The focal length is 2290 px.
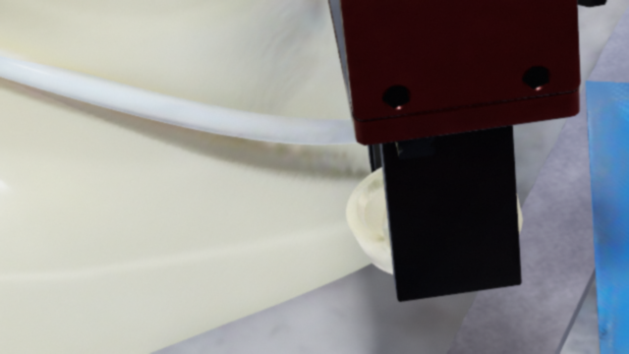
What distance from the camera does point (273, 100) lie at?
25.33 inches

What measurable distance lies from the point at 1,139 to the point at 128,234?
0.150 ft

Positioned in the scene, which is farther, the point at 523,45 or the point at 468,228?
the point at 468,228

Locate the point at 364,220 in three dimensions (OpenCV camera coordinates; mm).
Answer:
(12, 10, 541)

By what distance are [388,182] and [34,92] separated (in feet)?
0.486

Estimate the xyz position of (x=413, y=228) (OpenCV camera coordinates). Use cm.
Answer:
(2.2, 1.1, 50.8)

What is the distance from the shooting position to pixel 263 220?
660 millimetres

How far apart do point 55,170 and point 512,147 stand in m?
0.175

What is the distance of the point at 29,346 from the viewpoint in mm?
645

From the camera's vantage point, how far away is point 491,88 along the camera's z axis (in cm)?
43.3

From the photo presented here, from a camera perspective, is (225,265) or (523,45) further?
(225,265)

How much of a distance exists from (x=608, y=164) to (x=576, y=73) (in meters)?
0.271

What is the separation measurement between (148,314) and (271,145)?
6.0cm

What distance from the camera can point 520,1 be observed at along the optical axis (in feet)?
1.388

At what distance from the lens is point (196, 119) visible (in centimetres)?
61.8

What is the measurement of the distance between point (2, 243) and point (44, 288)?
0.74 inches

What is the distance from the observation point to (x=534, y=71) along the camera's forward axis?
432 millimetres

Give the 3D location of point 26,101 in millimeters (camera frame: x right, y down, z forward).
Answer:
(-77, -20, 616)

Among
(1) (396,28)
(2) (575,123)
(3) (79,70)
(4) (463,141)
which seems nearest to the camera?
(1) (396,28)

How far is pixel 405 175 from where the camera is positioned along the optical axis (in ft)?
1.635

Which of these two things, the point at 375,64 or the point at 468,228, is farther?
the point at 468,228

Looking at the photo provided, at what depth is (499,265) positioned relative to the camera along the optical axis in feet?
1.695

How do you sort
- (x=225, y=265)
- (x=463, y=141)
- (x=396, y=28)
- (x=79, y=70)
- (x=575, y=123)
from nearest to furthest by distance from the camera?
(x=396, y=28) < (x=463, y=141) < (x=79, y=70) < (x=225, y=265) < (x=575, y=123)
